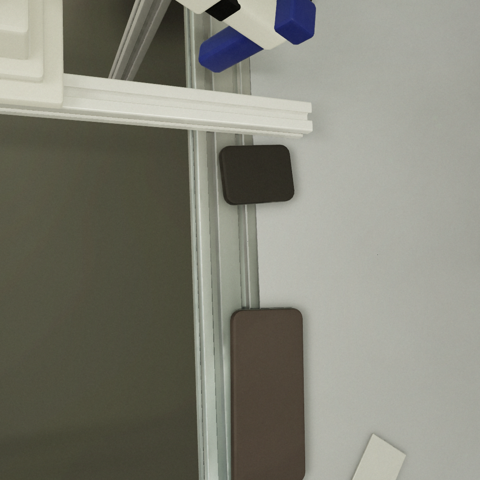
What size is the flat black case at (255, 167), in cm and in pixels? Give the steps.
Physical span ≈ 5.9 cm
Edges: (254, 144), (258, 203)
Apparent span = √((258 - 254)² + (203 - 144)²) = 59 px
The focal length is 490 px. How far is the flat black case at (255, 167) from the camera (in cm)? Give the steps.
Distance = focal length × physical span / apparent span = 490 × 5.9 / 59 = 49.0 cm
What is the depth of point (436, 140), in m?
0.590
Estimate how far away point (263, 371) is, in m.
0.465
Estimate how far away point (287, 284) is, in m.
0.495
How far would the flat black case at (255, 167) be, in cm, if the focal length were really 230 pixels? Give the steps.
Distance = focal length × physical span / apparent span = 230 × 5.9 / 59 = 23.0 cm
